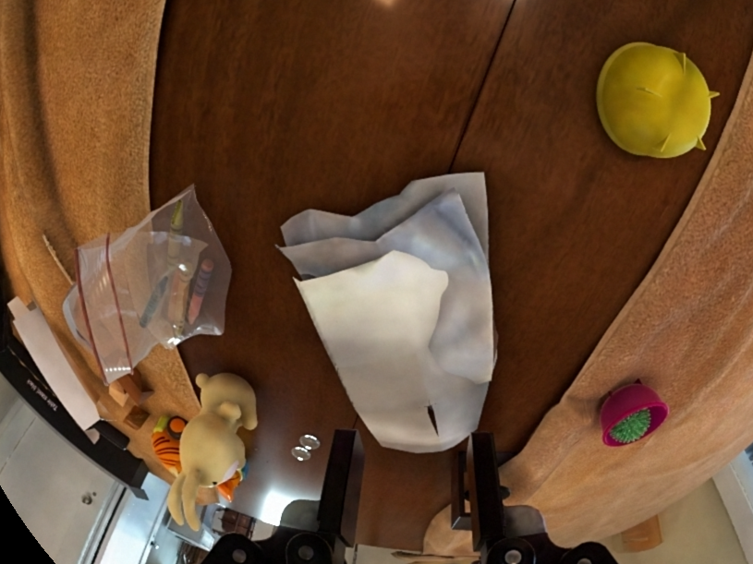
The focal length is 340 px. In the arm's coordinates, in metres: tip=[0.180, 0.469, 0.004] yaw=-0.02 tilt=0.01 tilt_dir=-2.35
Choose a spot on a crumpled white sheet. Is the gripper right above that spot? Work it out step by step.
Crumpled white sheet: pixel (416, 299)
Where the gripper would land: (420, 306)
Gap right in the picture ≈ -0.002 m
Gap up in the picture ≈ 0.005 m
Picture right, in the arm's axes = (cos(yaw), sin(yaw)) = (cos(-0.02), sin(-0.02)) = (1.000, -0.020)
Picture up, in the arm's axes = (-sin(yaw), cos(yaw)) = (0.020, 1.000)
Move = gap right * picture right + gap up * picture up = -0.002 * (1.000, -0.020) + 0.005 * (0.020, 1.000) = (-0.002, 0.005) m
Goal = tip + move = (0.180, 0.469) + (-0.002, 0.005) = (0.178, 0.474) m
Length of the move = sqrt((-0.002)^2 + 0.005^2) = 0.005 m
Lined up (within 0.02 m)? 0.005 < 0.02, so yes
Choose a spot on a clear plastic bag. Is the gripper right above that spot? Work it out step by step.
Clear plastic bag: pixel (164, 283)
Where the gripper would land: (420, 306)
Gap right in the picture ≈ -0.153 m
Gap up in the picture ≈ 0.014 m
Picture right, in the arm's axes = (cos(yaw), sin(yaw)) = (cos(-0.02), sin(-0.02)) = (1.000, -0.020)
Picture up, in the arm's axes = (-sin(yaw), cos(yaw)) = (0.020, 1.000)
Move = gap right * picture right + gap up * picture up = -0.153 * (1.000, -0.020) + 0.014 * (0.020, 1.000) = (-0.153, 0.017) m
Goal = tip + move = (0.180, 0.469) + (-0.153, 0.017) = (0.027, 0.486) m
Length of the move = sqrt((-0.153)^2 + 0.017^2) = 0.154 m
Lined up (within 0.02 m)? 0.154 >= 0.02, so no
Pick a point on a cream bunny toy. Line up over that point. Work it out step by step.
Cream bunny toy: pixel (202, 440)
Where the gripper would land: (420, 306)
Gap right in the picture ≈ -0.143 m
Gap up in the picture ≈ -0.081 m
Picture right, in the arm's axes = (cos(yaw), sin(yaw)) = (cos(-0.02), sin(-0.02)) = (1.000, -0.020)
Picture up, in the arm's axes = (-sin(yaw), cos(yaw)) = (0.020, 1.000)
Move = gap right * picture right + gap up * picture up = -0.143 * (1.000, -0.020) + (-0.081) * (0.020, 1.000) = (-0.145, -0.078) m
Goal = tip + move = (0.180, 0.469) + (-0.145, -0.078) = (0.035, 0.391) m
Length of the move = sqrt((-0.145)^2 + (-0.078)^2) = 0.165 m
Already lined up (within 0.02 m)? 0.165 >= 0.02, so no
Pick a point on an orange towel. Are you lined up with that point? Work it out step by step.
Orange towel: pixel (735, 331)
Where the gripper would land: (420, 306)
Gap right in the picture ≈ 0.276 m
Gap up in the picture ≈ -0.054 m
Picture right, in the arm's axes = (cos(yaw), sin(yaw)) = (cos(-0.02), sin(-0.02)) = (1.000, -0.020)
Picture up, in the arm's axes = (-sin(yaw), cos(yaw)) = (0.020, 1.000)
Move = gap right * picture right + gap up * picture up = 0.276 * (1.000, -0.020) + (-0.054) * (0.020, 1.000) = (0.275, -0.060) m
Goal = tip + move = (0.180, 0.469) + (0.275, -0.060) = (0.455, 0.409) m
Length of the move = sqrt(0.275^2 + (-0.060)^2) = 0.281 m
Lined up (within 0.02 m)? 0.281 >= 0.02, so no
